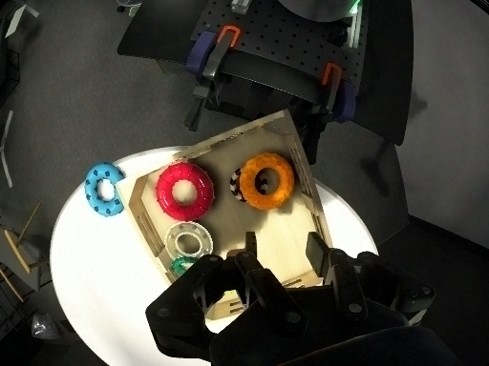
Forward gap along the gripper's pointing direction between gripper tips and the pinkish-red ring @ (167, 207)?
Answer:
14.3 cm
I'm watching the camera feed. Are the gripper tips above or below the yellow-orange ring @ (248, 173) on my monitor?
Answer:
below
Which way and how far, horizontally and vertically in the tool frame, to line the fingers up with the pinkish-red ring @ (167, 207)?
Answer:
left by 14.9 cm, down by 1.5 cm
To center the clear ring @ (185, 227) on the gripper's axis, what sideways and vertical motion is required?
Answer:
left by 12.4 cm, down by 5.0 cm
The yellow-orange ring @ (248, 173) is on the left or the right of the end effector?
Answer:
left
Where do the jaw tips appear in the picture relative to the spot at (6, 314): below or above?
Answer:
above
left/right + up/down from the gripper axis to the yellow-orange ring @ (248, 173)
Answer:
left by 2.3 cm, up by 3.7 cm
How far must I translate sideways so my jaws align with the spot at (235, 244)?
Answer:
left by 4.5 cm
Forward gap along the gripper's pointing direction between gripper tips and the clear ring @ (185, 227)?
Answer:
14.9 cm
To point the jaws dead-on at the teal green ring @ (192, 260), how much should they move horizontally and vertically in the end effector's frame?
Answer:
left by 11.3 cm, down by 10.2 cm
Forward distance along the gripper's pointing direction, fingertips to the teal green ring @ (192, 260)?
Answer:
13.2 cm
